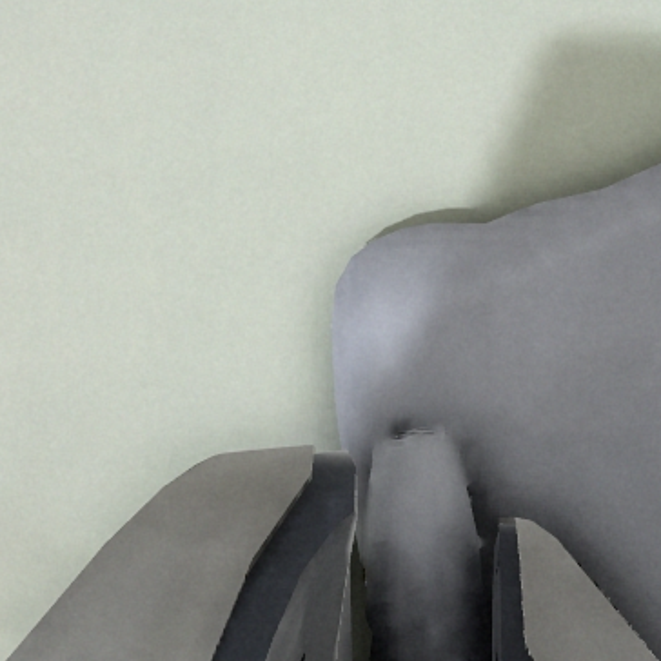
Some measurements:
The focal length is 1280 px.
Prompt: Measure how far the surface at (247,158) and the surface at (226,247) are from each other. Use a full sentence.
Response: Going straight from the surface at (247,158) to the surface at (226,247) covers 9 millimeters.

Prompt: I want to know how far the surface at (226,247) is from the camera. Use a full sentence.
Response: The estimated depth of the surface at (226,247) from the camera is 127 millimeters.

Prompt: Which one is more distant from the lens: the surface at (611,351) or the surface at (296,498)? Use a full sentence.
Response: Of the pair the surface at (611,351) and the surface at (296,498), the one farther out is the surface at (611,351).

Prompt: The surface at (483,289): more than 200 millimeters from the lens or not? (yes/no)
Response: No.

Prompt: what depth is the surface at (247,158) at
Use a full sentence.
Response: The camera's distance to the surface at (247,158) comes out to 127 millimeters.

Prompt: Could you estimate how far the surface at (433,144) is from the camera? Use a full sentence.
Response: The estimated depth of the surface at (433,144) from the camera is 125 millimeters.

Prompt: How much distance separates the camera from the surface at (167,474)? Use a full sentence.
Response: Judging by eye, the surface at (167,474) is 127 millimeters from the camera.

